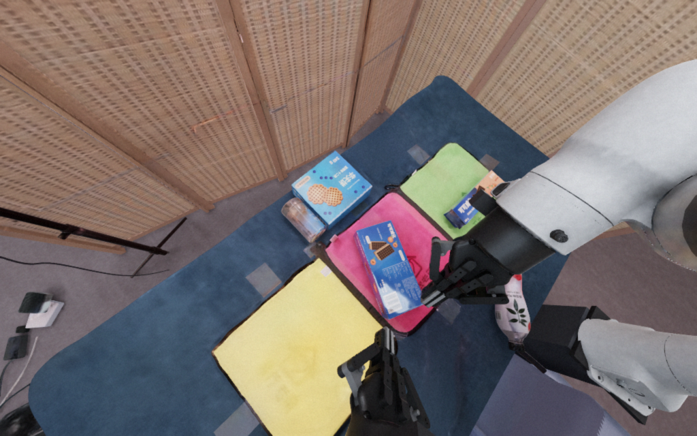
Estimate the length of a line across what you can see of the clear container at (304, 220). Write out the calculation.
True span ≈ 10.3 cm
Opposite edges: (292, 207), (319, 236)
Span in the image = √((319 - 292)² + (236 - 207)²) = 40 px
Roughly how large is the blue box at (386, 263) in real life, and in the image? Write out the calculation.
True span ≈ 21.2 cm
Opposite edges: (373, 225), (404, 312)
Span in the image = √((404 - 373)² + (312 - 225)²) = 92 px
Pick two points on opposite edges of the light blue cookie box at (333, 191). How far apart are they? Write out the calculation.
True span ≈ 15.4 cm
Opposite edges: (313, 167), (350, 211)
Span in the image = √((350 - 313)² + (211 - 167)²) = 57 px
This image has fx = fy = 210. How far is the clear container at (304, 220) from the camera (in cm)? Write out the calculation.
Distance = focal length · true span / span in the image = 210 · 10.3 / 40 = 54.1 cm
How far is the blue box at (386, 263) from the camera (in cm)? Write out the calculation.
Distance = focal length · true span / span in the image = 210 · 21.2 / 92 = 48.4 cm
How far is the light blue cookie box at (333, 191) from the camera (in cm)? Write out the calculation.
Distance = focal length · true span / span in the image = 210 · 15.4 / 57 = 56.7 cm
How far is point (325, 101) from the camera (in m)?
1.033
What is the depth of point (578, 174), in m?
0.194
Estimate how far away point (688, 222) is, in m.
0.138
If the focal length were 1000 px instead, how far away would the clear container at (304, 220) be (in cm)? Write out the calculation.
Distance = focal length · true span / span in the image = 1000 · 10.3 / 40 = 257.5 cm
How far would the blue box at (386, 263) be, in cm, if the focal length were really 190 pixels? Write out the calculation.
Distance = focal length · true span / span in the image = 190 · 21.2 / 92 = 43.8 cm
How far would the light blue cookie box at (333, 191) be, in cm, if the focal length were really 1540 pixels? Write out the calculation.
Distance = focal length · true span / span in the image = 1540 · 15.4 / 57 = 416.1 cm
